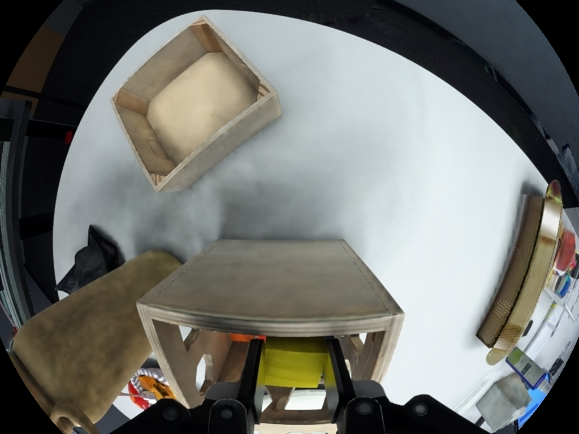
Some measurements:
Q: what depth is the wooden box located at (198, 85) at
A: approx. 19.8 cm
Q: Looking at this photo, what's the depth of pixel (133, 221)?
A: approx. 22.9 cm
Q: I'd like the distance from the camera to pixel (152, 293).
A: approx. 10.2 cm
